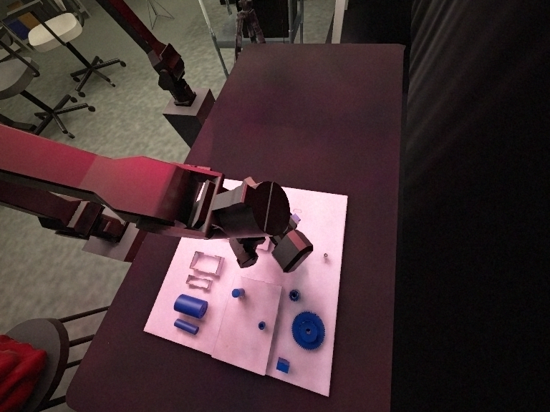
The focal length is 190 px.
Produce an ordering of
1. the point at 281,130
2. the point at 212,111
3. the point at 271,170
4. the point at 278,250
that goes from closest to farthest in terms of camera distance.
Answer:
the point at 278,250 → the point at 271,170 → the point at 281,130 → the point at 212,111

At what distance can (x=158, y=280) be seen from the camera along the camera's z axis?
0.438 metres

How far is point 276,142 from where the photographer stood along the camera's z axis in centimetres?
55.0

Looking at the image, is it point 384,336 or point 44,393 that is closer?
point 384,336

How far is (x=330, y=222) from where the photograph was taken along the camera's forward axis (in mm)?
430

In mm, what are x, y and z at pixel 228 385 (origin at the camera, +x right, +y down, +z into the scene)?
(-86, 334, 345)

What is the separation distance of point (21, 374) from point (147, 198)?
975 millimetres

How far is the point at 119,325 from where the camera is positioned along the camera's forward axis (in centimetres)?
41.0

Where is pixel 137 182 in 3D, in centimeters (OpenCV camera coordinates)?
(-13.2, -2.2, 17.8)

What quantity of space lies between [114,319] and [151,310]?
0.087 meters

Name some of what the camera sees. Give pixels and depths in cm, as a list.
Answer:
- blue disc (311,320): 35.2 cm
- stool (29,332): 73.1 cm
- large blue cylinder (188,307): 36.9 cm

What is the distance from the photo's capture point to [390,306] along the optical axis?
1.176ft

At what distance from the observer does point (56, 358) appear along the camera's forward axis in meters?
0.682

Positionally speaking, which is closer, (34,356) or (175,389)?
(175,389)

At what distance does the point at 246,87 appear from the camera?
26.16 inches

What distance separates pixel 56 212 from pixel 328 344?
0.553 m

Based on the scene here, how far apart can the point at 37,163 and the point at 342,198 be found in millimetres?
467

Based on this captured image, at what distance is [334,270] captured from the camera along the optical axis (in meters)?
0.390
